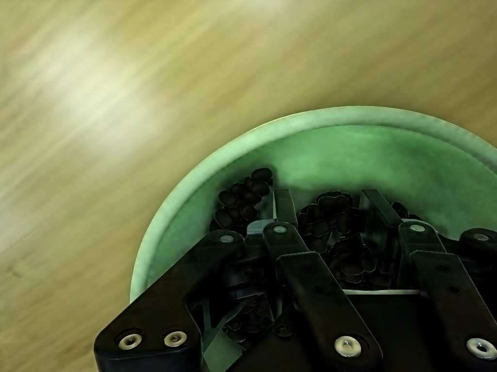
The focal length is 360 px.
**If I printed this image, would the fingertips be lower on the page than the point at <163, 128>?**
yes

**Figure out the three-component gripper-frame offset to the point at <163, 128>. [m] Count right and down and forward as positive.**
[-0.074, -0.036, +0.007]

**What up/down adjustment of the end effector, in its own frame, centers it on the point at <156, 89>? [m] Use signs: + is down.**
-0.053

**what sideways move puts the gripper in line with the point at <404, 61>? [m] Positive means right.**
+0.031

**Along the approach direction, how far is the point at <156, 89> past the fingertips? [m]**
0.008

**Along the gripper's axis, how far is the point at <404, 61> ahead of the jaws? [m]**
0.009

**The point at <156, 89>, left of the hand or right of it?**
left

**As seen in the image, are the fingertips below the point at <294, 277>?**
no

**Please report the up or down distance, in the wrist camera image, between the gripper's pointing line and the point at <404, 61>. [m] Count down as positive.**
-0.065

